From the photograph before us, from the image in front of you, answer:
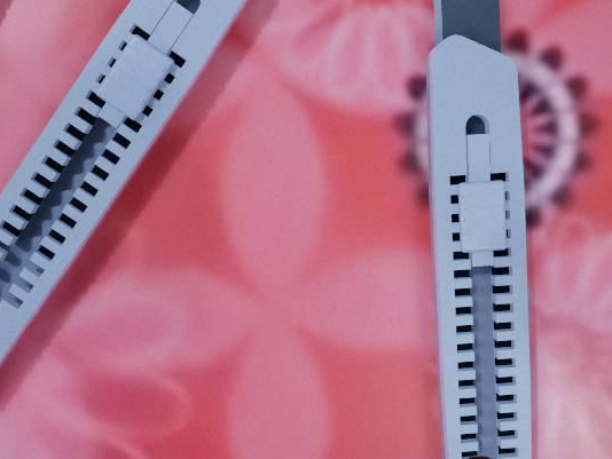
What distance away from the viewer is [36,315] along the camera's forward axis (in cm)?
19.7

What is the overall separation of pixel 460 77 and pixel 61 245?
0.359ft

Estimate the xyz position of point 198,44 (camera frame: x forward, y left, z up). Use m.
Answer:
(0.189, 0.027, 0.046)

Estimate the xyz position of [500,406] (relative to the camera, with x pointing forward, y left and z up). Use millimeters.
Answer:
(199, -52, -47)

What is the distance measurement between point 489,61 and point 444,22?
0.02 meters

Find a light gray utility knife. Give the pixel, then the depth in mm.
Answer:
(478, 319), 203 mm

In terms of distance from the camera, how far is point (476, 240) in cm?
19.3

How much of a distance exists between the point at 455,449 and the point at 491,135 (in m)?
0.08

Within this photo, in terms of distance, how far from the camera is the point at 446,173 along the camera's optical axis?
0.19m

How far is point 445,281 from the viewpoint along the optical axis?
0.20m

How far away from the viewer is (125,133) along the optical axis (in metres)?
0.19

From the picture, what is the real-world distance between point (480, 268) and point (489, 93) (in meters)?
0.05

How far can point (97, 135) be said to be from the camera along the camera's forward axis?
0.20 m

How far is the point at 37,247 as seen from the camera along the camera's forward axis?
7.74 inches

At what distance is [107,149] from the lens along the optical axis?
19.2cm
